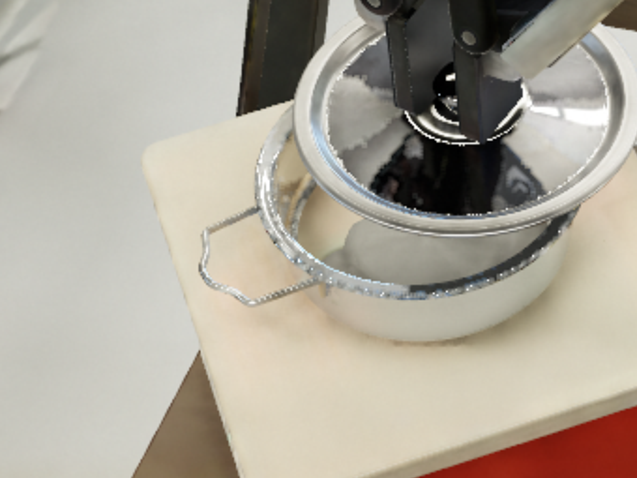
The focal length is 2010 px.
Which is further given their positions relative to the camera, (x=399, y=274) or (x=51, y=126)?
(x=51, y=126)

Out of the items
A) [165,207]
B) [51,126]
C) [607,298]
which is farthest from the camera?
[51,126]

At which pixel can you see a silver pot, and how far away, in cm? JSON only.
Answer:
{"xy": [411, 272], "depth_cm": 61.1}

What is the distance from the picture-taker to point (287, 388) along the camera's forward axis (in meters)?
0.590

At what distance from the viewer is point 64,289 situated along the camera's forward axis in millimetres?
1716

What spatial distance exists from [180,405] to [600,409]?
0.660ft

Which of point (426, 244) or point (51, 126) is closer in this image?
point (426, 244)

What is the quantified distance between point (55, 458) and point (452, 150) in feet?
3.599

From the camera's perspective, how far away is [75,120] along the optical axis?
1.846 metres

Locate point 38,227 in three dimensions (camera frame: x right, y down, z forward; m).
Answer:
(-0.246, -0.010, 1.766)

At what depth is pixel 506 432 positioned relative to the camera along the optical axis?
1.880 ft

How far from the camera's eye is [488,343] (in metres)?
0.592

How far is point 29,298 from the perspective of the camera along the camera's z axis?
171.4 cm

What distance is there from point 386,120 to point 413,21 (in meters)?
0.038

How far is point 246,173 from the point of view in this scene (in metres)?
0.646

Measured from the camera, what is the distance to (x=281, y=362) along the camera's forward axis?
596 mm

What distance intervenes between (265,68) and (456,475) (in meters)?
0.271

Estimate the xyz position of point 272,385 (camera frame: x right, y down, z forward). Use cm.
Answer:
(-1.3, 4.3, 59.1)
